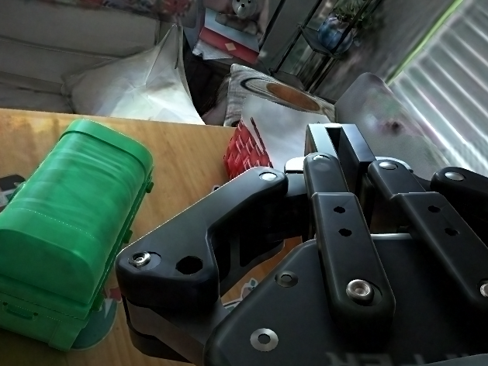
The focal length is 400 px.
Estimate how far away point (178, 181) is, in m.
0.438
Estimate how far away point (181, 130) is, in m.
0.499
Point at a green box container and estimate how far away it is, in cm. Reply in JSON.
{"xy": [71, 246], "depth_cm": 21.9}
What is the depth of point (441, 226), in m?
0.091
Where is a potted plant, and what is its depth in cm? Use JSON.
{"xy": [330, 36], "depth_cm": 185.5}
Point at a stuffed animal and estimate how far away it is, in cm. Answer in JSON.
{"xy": [235, 23], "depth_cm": 167.2}
